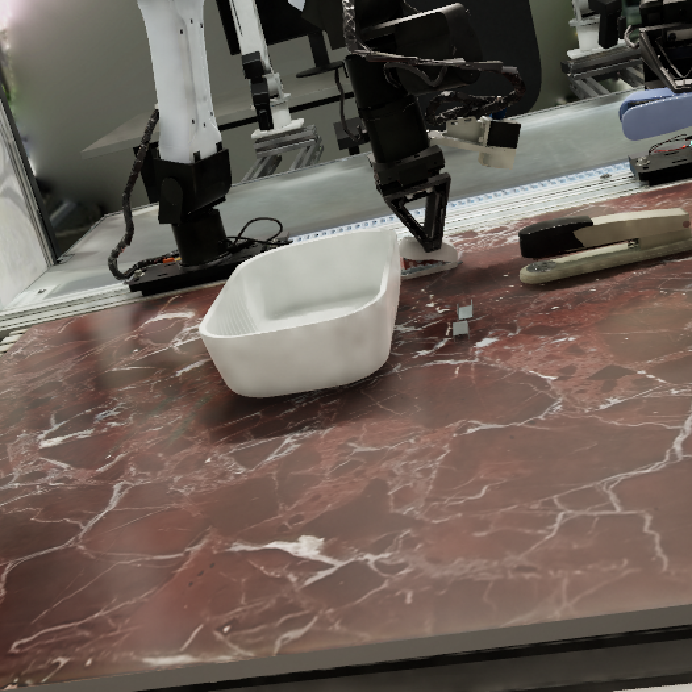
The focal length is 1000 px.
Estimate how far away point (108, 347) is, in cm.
109.0
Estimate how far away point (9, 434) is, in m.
0.93
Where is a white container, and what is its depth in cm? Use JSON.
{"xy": [280, 307], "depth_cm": 102.9}
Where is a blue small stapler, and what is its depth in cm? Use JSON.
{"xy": [670, 112], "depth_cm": 75.6}
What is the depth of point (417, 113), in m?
0.97
